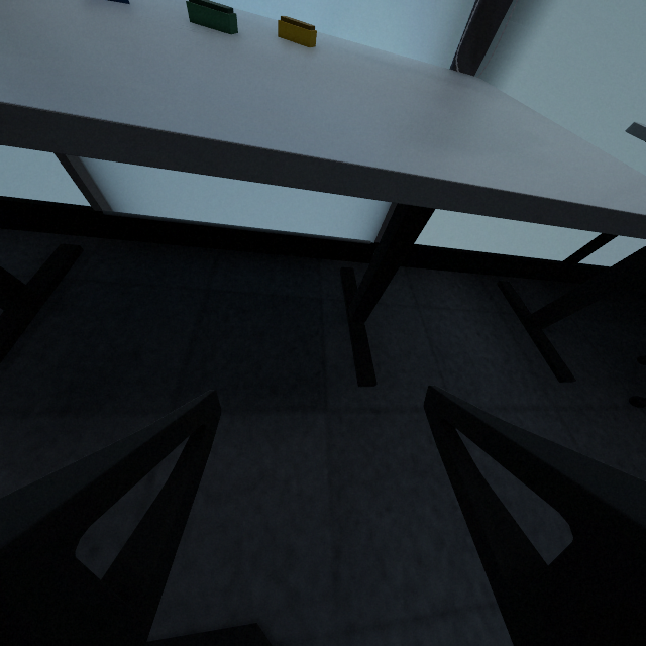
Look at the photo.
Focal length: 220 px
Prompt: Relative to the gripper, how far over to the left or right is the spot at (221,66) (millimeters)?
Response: 107 mm to the left.

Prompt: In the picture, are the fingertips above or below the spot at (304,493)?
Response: Above.

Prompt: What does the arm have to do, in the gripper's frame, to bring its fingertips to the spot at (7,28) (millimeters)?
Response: 271 mm to the left, 226 mm up and 212 mm forward.

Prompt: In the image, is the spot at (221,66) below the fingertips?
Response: No.

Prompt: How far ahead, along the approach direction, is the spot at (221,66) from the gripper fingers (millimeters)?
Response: Approx. 269 mm.

